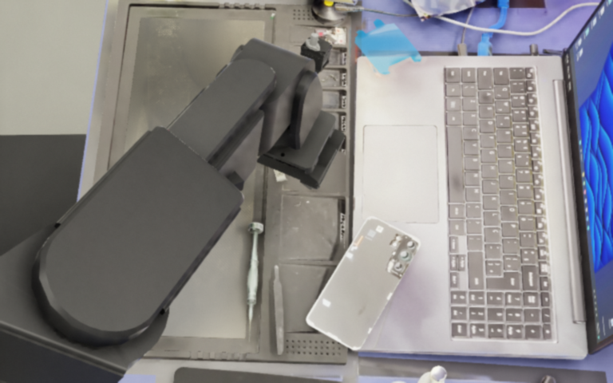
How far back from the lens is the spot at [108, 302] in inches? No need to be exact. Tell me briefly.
The camera is 21 inches from the spot at [108, 302].

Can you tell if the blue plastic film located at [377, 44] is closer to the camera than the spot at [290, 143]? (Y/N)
N.

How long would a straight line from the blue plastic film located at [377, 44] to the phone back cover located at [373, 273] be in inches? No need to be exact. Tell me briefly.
About 12 inches.

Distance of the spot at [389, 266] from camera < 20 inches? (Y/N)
N.

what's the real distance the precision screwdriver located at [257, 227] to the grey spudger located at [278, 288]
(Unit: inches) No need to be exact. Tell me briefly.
That's roughly 3 inches.

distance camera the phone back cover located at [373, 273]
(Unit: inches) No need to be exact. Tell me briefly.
The phone back cover located at [373, 273] sits about 38 inches away.

